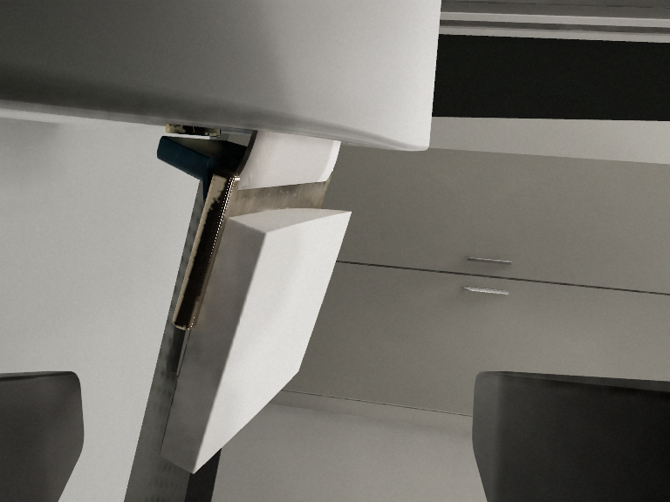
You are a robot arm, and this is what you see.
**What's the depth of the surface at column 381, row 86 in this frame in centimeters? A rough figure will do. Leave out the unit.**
12

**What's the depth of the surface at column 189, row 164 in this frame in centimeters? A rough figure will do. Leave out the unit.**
9

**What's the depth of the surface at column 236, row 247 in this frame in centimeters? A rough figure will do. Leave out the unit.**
8

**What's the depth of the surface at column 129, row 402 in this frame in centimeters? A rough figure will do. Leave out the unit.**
31

